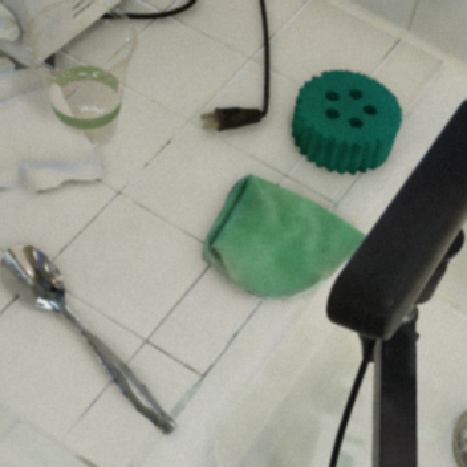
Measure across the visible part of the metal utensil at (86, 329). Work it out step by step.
Real size ≈ 17.8 cm
Endpoints: (6, 249), (153, 396)
Apparent size = √((153 - 6)² + (396 - 249)²) = 208 px
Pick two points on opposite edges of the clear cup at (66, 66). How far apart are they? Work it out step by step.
Real size ≈ 8.0 cm
Endpoints: (32, 58), (124, 81)
Apparent size = √((124 - 32)² + (81 - 58)²) = 95 px
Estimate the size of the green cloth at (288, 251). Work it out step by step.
Real size ≈ 11.3 cm
Endpoints: (217, 216), (332, 273)
Apparent size = √((332 - 217)² + (273 - 216)²) = 128 px
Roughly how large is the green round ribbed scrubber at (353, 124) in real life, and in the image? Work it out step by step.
Real size ≈ 9.9 cm
Endpoints: (295, 102), (393, 140)
Apparent size = √((393 - 295)² + (140 - 102)²) = 105 px
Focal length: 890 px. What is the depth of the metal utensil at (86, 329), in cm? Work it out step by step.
Distance from the camera = focal length · real size / apparent size = 890 · 17.8 / 208 = 76.2 cm
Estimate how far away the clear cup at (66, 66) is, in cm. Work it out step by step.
Distance from the camera = focal length · real size / apparent size = 890 · 8.0 / 95 = 74.9 cm
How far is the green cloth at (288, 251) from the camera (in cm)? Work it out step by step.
Distance from the camera = focal length · real size / apparent size = 890 · 11.3 / 128 = 78.6 cm
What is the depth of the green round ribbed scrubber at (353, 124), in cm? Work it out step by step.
Distance from the camera = focal length · real size / apparent size = 890 · 9.9 / 105 = 83.9 cm
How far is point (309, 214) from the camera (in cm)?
79.5
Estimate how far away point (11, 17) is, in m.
0.80
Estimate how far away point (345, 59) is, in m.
0.93
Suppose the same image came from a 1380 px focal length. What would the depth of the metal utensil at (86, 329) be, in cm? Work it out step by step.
Distance from the camera = focal length · real size / apparent size = 1380 · 17.8 / 208 = 118.1 cm
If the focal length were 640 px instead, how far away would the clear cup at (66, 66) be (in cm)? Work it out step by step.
Distance from the camera = focal length · real size / apparent size = 640 · 8.0 / 95 = 53.9 cm
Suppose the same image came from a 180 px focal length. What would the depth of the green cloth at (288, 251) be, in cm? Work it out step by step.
Distance from the camera = focal length · real size / apparent size = 180 · 11.3 / 128 = 15.9 cm
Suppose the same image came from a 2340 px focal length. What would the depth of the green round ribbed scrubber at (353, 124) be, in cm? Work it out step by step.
Distance from the camera = focal length · real size / apparent size = 2340 · 9.9 / 105 = 220.6 cm
